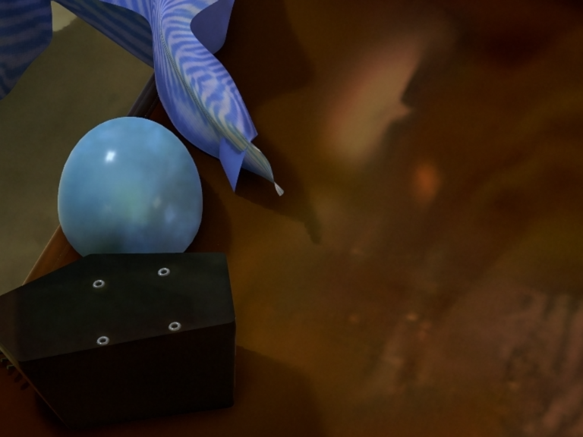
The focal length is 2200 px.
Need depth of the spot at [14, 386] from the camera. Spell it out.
Nine hundred forty-seven millimetres

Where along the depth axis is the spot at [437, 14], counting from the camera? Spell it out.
One thousand seventy-seven millimetres

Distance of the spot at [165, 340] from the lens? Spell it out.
Eight hundred ninety-nine millimetres

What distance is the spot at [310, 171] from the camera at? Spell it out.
One thousand nineteen millimetres

